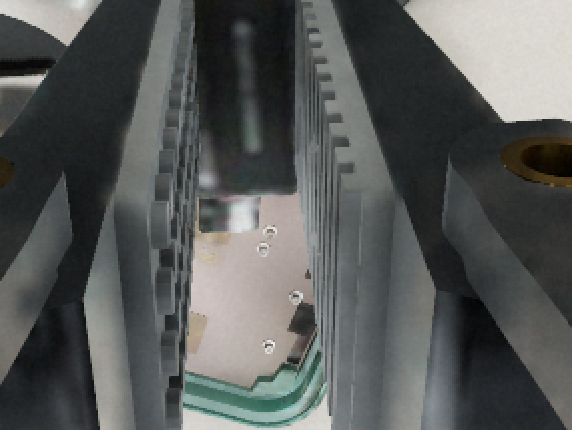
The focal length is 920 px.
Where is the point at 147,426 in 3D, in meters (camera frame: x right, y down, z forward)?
(-0.010, 0.015, 0.064)

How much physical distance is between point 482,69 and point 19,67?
0.244 feet

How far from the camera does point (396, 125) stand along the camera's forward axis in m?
0.063

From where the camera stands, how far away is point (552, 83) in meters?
0.155

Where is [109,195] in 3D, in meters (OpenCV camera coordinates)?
(-0.011, -0.001, 0.055)

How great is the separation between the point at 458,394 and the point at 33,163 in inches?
0.98

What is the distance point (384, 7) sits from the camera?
88 millimetres

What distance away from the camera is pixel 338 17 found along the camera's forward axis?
88 mm

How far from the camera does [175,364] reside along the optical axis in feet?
0.206

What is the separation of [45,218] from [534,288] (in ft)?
0.073

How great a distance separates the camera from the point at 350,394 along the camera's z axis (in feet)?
0.212

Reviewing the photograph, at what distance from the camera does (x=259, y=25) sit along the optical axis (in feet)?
0.338

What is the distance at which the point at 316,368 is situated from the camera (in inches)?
6.68

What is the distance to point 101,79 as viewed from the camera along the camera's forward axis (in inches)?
2.82

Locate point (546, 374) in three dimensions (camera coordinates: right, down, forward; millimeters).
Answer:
(10, 6, 37)
